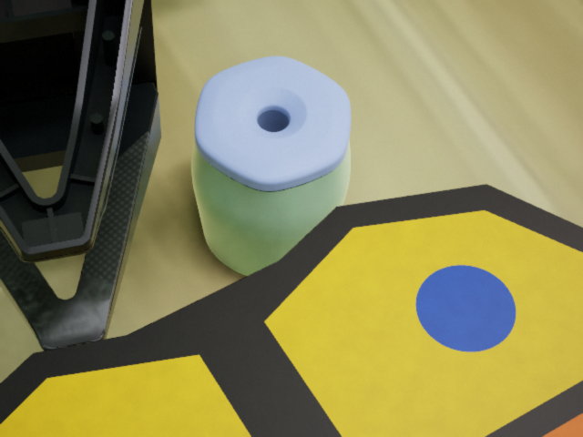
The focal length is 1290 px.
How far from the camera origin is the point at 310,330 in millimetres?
278

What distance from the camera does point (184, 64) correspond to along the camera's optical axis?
0.456m

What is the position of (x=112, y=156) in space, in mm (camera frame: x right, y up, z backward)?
(-38, 13, -275)

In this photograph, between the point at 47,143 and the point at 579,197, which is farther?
the point at 579,197

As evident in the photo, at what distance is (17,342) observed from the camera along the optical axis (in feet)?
1.283

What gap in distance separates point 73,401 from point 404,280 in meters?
0.076

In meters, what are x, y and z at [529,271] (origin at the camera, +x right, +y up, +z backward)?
(0.053, -0.012, -0.289)

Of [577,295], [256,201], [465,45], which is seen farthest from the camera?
[465,45]

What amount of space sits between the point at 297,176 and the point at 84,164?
0.097 metres

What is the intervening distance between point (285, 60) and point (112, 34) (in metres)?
0.108

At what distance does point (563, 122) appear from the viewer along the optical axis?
44.8cm

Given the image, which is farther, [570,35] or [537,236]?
[570,35]

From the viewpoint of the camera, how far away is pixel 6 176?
0.893 feet

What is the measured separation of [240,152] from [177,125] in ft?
0.275

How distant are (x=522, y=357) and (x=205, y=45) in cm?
22.1

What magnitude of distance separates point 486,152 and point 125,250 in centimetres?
16.7

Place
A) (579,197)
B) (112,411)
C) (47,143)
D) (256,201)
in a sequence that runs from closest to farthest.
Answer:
(112,411)
(47,143)
(256,201)
(579,197)

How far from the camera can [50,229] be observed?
26.4cm

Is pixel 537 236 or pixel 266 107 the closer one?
pixel 537 236

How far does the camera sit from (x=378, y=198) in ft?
1.399

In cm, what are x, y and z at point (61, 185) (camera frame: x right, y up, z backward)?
(-4.7, 0.7, -26.7)

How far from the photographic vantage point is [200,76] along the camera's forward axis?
1.486ft

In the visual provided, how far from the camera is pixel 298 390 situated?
10.64 inches
